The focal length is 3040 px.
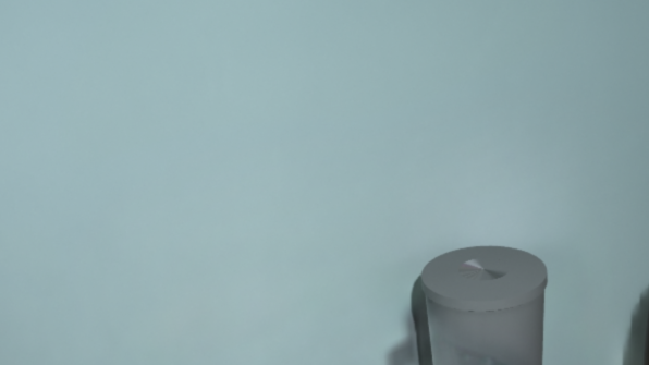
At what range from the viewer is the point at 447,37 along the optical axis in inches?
142.19

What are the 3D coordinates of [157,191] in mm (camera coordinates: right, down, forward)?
(-189, 10, 3432)

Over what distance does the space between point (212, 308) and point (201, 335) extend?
0.033 metres

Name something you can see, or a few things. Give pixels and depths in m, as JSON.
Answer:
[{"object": "blender", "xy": [475, 335], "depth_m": 3.556}]

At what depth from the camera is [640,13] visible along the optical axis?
3784 millimetres

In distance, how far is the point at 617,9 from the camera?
3.759 meters

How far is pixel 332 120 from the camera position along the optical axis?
354.9 centimetres

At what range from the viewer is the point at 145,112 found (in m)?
3.389

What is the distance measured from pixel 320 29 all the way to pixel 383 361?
456 mm

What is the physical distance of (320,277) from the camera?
361.3cm

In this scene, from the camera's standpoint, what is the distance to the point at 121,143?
338.3cm

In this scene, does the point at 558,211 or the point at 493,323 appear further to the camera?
the point at 558,211

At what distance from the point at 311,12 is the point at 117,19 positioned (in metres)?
0.263

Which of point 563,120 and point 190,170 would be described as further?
point 563,120

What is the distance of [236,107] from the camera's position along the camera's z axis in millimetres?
3461

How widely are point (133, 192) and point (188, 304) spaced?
0.172 metres

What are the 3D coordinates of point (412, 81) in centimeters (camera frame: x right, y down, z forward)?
(10.4, -12.0, 360.1)

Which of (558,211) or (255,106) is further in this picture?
(558,211)
